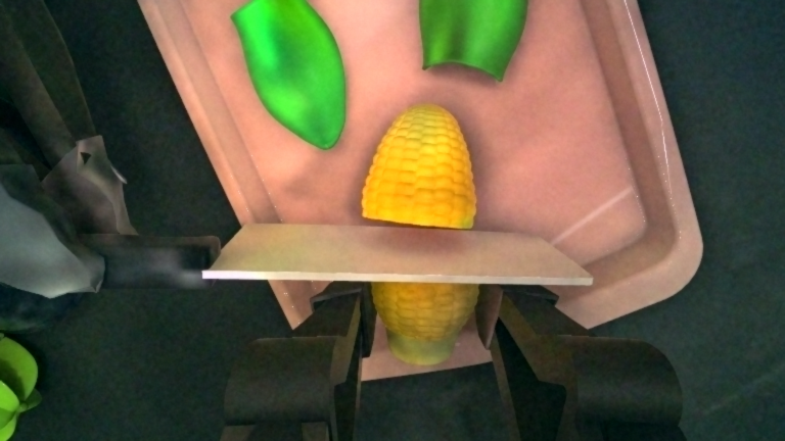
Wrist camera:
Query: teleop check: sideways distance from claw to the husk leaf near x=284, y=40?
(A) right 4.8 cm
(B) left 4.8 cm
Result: B
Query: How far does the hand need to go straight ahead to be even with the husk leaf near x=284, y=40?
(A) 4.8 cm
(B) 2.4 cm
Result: B
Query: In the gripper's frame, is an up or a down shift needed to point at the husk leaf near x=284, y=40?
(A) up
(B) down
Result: A
